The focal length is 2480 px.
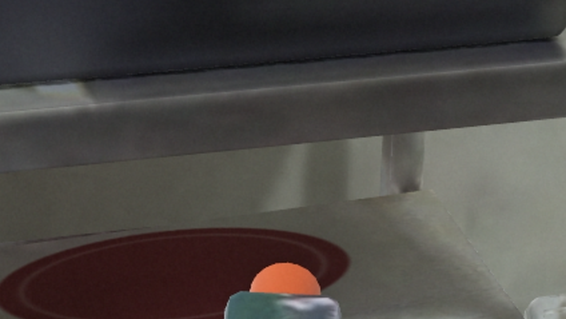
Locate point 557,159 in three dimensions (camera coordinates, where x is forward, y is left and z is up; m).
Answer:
(2.224, -0.247, 0.000)

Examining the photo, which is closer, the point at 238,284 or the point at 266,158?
the point at 238,284

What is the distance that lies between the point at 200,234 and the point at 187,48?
421 millimetres

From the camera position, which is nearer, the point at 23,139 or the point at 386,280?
the point at 23,139

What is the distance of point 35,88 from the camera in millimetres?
1464

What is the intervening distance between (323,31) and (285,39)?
0.03 m

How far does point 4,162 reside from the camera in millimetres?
1442

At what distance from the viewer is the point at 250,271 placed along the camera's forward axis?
1823mm

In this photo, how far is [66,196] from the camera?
208.2cm

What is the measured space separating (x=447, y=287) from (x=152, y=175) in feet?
1.30

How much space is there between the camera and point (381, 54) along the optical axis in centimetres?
153.7

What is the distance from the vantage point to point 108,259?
6.051 feet

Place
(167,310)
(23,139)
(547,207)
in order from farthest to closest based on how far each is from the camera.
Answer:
1. (547,207)
2. (167,310)
3. (23,139)

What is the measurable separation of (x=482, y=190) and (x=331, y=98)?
2.410ft

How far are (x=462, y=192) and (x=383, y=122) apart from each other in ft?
2.30

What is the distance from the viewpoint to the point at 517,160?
7.255ft

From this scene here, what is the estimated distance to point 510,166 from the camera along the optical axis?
2.21 m

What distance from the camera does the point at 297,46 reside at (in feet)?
4.95

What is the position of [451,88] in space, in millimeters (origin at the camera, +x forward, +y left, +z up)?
(1519, -104, 43)

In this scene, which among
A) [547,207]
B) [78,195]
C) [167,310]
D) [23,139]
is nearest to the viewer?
[23,139]

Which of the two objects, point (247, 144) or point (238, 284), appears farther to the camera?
point (238, 284)

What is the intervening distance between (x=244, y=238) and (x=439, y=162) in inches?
13.93

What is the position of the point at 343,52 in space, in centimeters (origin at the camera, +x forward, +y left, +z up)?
(152.2, -3.7, 6.6)
